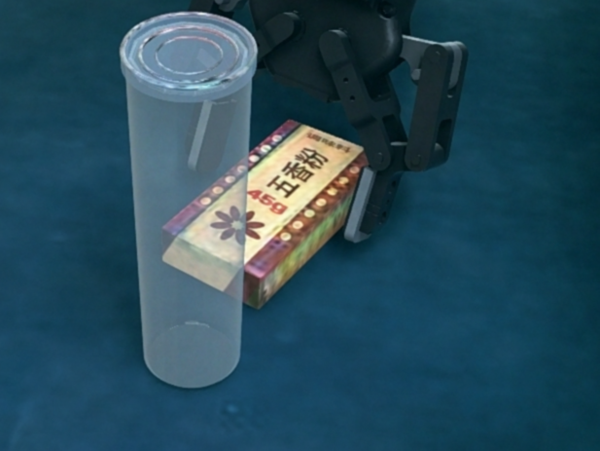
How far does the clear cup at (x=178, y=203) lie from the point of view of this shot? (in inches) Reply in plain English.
Around 21.7 inches.

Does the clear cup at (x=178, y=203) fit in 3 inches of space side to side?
yes

